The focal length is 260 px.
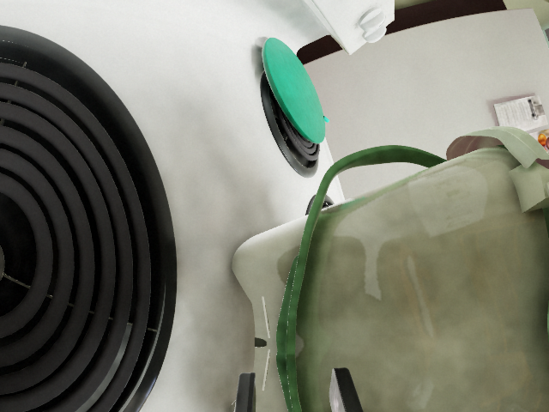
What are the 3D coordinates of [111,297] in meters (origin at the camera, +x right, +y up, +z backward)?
(-0.085, -0.048, -0.110)

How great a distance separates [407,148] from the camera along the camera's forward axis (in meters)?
0.197

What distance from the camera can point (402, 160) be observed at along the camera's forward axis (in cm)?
21.0

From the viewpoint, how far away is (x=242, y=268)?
20.3cm

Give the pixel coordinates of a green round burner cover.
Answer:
(288, 85)

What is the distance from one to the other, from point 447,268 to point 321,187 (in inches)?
3.81

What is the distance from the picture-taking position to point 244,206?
0.245 metres

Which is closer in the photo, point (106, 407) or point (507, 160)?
point (106, 407)

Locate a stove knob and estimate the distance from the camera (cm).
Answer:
[376,14], 30.6 cm

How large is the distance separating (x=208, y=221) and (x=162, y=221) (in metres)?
0.049

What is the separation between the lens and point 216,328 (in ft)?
0.588

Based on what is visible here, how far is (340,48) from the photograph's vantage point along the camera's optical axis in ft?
2.301

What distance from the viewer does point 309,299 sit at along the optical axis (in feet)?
0.541

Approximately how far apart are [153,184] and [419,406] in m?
0.209

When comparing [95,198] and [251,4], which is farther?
[251,4]

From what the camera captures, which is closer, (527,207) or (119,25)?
(527,207)

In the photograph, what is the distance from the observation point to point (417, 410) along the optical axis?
3.70 inches

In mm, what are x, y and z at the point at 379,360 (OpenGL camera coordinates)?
(62, -92, -125)

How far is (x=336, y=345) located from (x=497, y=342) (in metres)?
0.101
